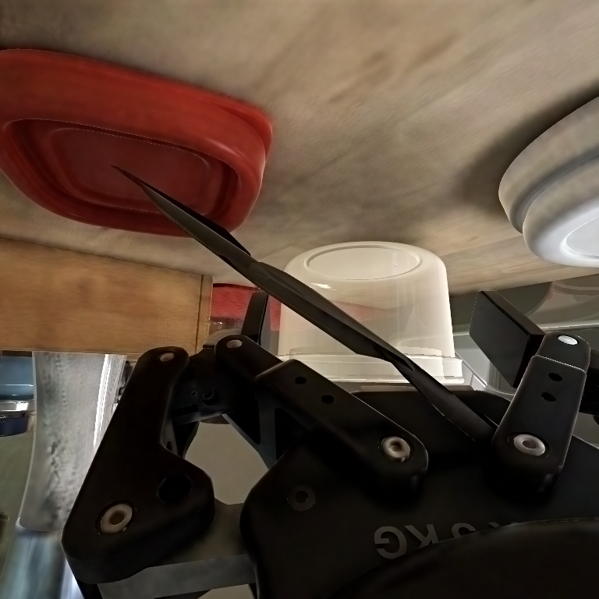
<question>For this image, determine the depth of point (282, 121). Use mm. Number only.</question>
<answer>91</answer>
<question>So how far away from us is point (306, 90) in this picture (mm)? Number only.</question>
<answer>81</answer>
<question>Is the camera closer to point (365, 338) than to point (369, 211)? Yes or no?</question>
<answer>Yes.</answer>
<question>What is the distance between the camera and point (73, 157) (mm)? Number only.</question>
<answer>99</answer>
